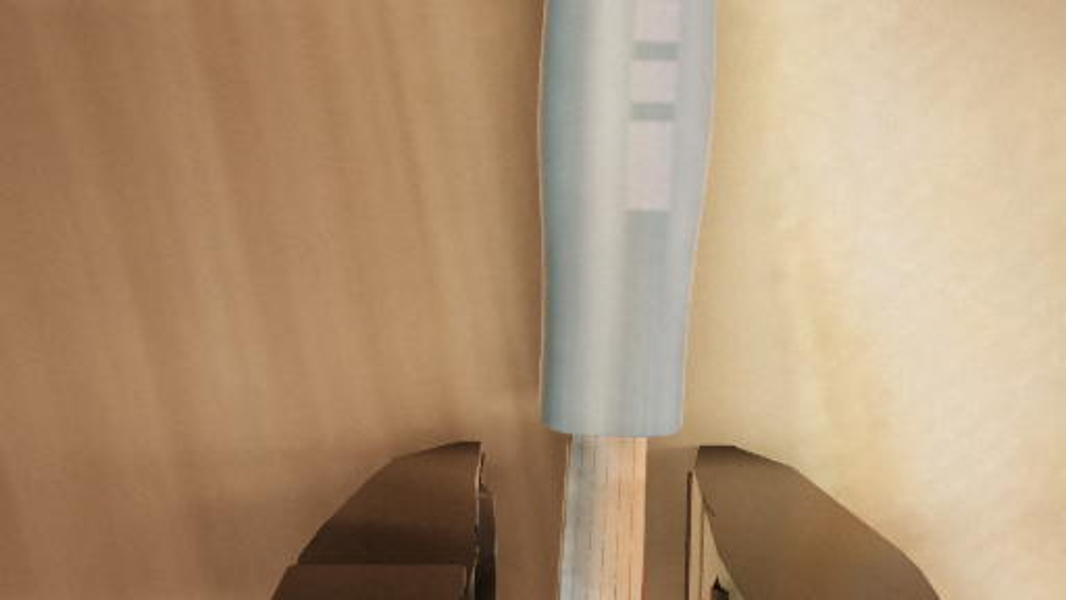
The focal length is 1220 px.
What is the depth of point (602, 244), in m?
0.11
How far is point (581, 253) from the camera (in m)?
0.11
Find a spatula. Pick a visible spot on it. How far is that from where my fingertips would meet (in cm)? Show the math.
Where the fingertips would meet: pixel (588, 543), depth ≈ 13.6 cm
Spatula: pixel (636, 313), depth ≈ 11.3 cm
Forward = object depth − fingertip depth = 11.3 − 13.6 = -2.3 cm
Right of the fingertips ≈ 0.3 cm
Down from the fingertips ≈ -2.6 cm
Total distance = √(forward² + right² + down²) = √((-2.3)² + 0.3² + (-2.6)²) = 3.5 cm
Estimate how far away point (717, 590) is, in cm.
10.2
